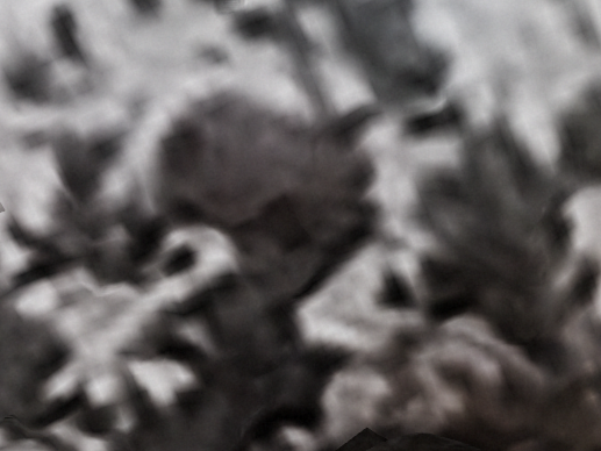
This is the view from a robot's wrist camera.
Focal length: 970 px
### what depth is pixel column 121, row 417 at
~11.1 cm

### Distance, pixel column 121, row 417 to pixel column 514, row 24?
~6.1 cm

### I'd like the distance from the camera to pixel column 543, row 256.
~9.5 cm

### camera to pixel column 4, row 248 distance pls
~10.6 cm

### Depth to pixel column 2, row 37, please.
~9.5 cm

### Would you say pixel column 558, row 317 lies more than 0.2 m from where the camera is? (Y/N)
N

